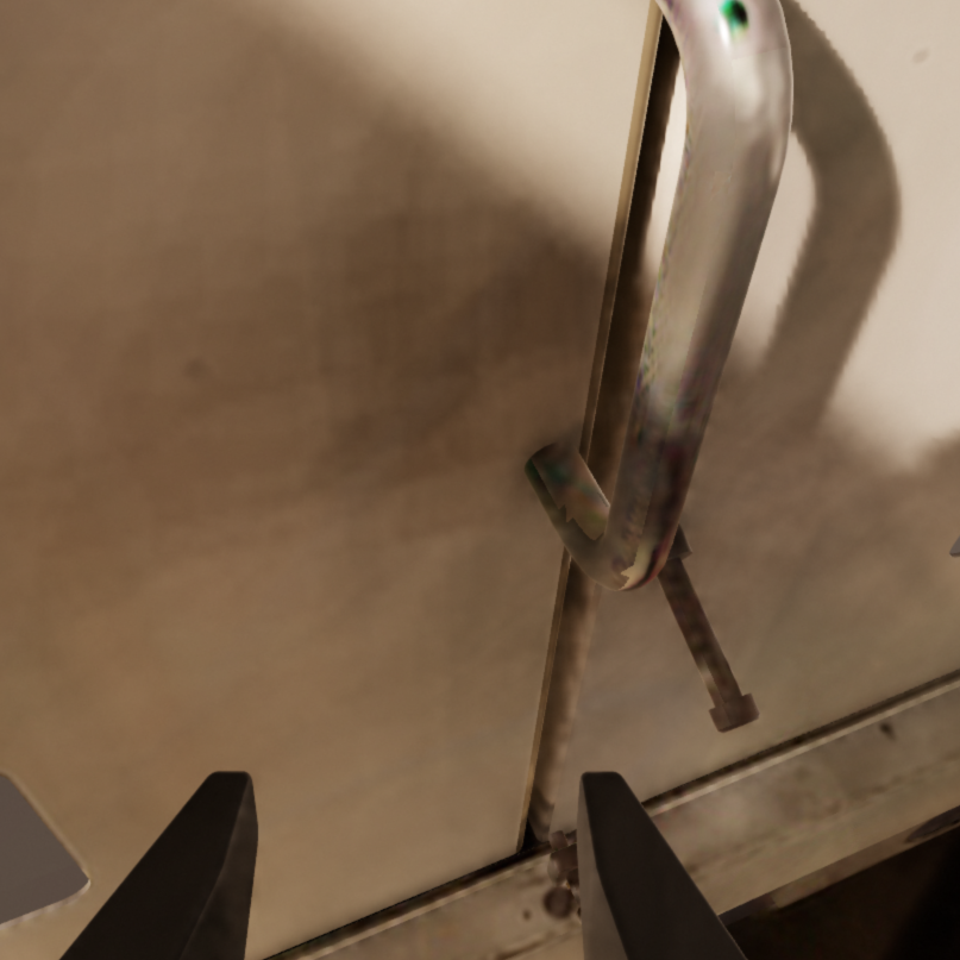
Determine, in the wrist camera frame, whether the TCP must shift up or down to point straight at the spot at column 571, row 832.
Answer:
down
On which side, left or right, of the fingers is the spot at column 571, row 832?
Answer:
right
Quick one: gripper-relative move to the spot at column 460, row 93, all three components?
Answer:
right: 5 mm / up: 58 mm / forward: 71 mm
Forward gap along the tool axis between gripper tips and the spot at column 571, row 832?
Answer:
223 mm
